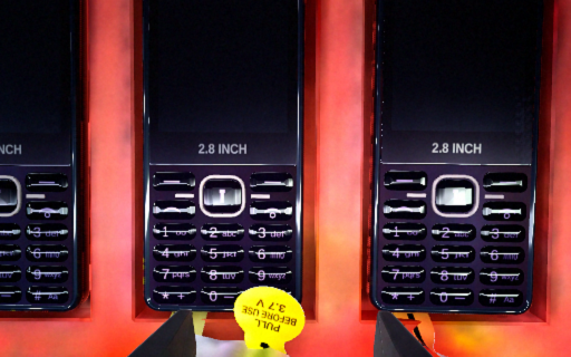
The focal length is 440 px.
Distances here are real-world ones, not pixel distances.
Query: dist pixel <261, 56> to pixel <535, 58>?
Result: The real-world distance between pixel <261, 56> and pixel <535, 58> is approximately 0.090 metres.
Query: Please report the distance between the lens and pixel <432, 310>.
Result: The range from the camera to pixel <432, 310> is 0.147 metres.
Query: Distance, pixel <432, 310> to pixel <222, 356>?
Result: As the crow flies, pixel <432, 310> to pixel <222, 356> is 0.071 metres.
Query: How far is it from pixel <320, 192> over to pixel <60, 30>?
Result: Pixel <320, 192> and pixel <60, 30> are 0.103 metres apart.
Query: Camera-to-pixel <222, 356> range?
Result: The distance between the lens and pixel <222, 356> is 0.136 metres.
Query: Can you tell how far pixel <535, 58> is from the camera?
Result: The camera sees pixel <535, 58> at a depth of 0.143 metres.
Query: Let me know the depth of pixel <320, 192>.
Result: The camera depth at pixel <320, 192> is 0.146 metres.
